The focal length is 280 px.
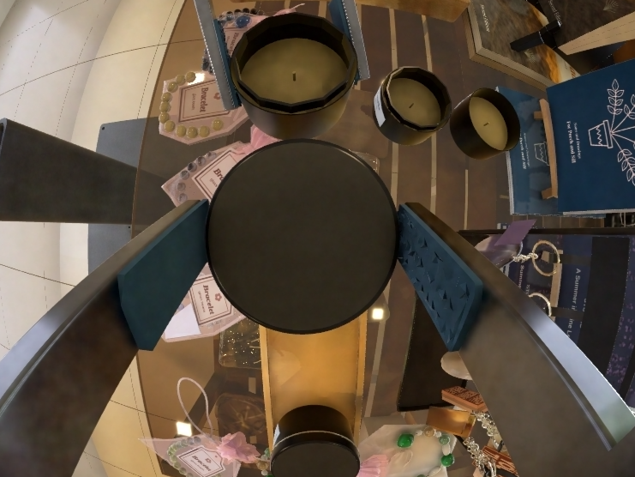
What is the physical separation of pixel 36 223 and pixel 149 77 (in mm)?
1027

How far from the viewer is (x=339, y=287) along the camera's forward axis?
0.295ft

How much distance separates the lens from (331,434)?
163 millimetres

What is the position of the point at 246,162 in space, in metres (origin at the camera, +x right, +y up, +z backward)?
(-0.023, 0.025, -0.088)

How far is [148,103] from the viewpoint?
1.034 m

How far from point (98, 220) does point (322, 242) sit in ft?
1.817

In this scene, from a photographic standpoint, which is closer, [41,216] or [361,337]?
[361,337]

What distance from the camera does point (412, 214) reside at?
83 mm

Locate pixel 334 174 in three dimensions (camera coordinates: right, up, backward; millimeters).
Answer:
(6, 21, -89)

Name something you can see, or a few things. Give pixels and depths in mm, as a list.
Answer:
- purplish-brown key charm (498, 253): 168 mm
- black candle tin (418, 111): 228 mm
- black keychain rack (607, 321): 84 mm
- pink pouch (190, 458): 230 mm

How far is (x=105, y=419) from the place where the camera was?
1.060 metres

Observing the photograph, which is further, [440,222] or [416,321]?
[416,321]

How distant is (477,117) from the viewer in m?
0.230

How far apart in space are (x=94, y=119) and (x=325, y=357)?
155.0cm

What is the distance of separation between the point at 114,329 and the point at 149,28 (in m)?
1.714

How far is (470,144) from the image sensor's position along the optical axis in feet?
0.752

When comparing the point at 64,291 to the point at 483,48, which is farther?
the point at 64,291

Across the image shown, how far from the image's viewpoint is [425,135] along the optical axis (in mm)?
214
